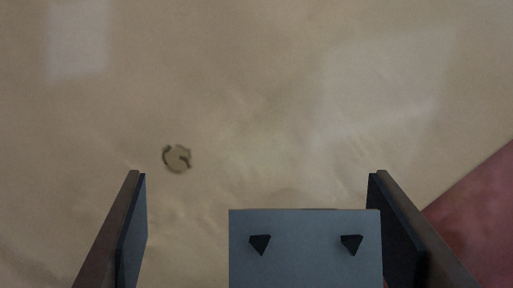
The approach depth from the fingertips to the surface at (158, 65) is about nine centimetres.
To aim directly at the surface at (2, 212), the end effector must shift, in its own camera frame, down.
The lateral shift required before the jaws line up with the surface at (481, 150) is fourteen centimetres right.
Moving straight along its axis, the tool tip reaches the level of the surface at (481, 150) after ten centimetres.
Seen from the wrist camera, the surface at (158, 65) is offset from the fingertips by five centimetres left.
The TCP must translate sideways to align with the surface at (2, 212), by fifteen centimetres left.
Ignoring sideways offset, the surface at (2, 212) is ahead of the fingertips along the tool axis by nine centimetres.
